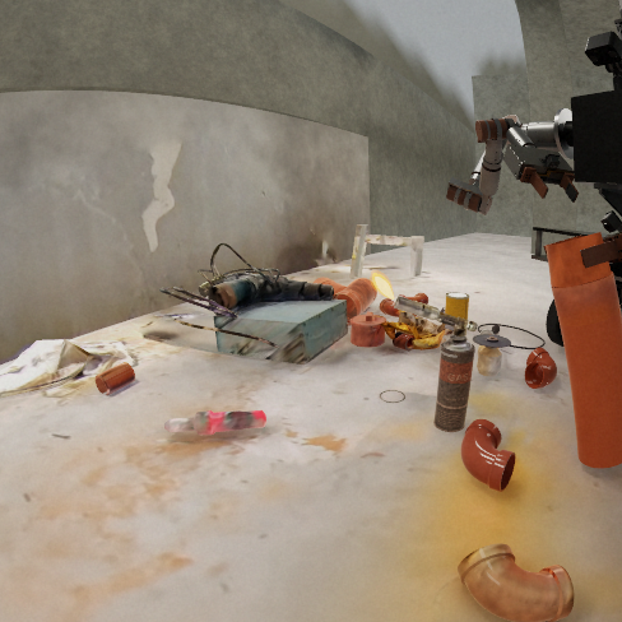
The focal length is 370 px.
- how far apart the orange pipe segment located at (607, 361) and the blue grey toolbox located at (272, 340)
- Between the orange pipe segment located at (607, 361) and the blue grey toolbox located at (272, 340), the distance is 838 mm.
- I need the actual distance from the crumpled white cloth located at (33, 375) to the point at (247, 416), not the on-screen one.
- Measured in 3D, the distance from the crumpled white cloth located at (33, 375) to the point at (247, 416) is 825 mm.
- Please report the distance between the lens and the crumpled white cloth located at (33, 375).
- From where the picture was taken, the crumpled white cloth located at (33, 375) is about 952 mm away.
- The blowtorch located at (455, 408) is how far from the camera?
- Seen from the camera, the blowtorch located at (455, 408) lies at a depth of 638 mm.
